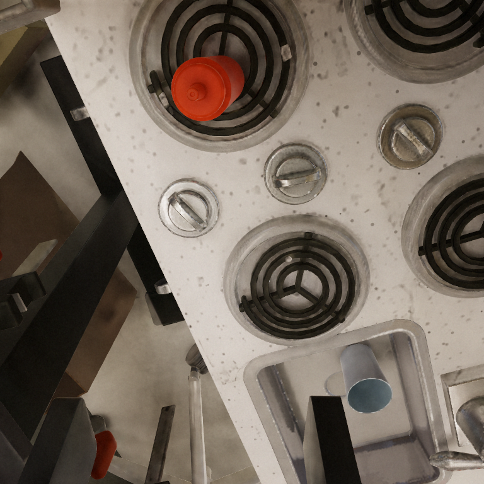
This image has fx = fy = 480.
I wonder which is closer to the gripper fingertips, the stove knob at pixel <196, 215> or the red bottle.
The red bottle
Work out how far the gripper fingertips are from the spot at <447, 373>.
437 mm
does the tool need to go right to center on the spot at <450, 41>
Return a boolean.
True
What's the approach distance from the fingertips to the spot at <450, 41>?
283 mm
How much do the fingers need to go left or right to get in line with the spot at <248, 51>?
Right 15 mm
how far till the fingertips are even with the spot at <248, 51>
282 mm
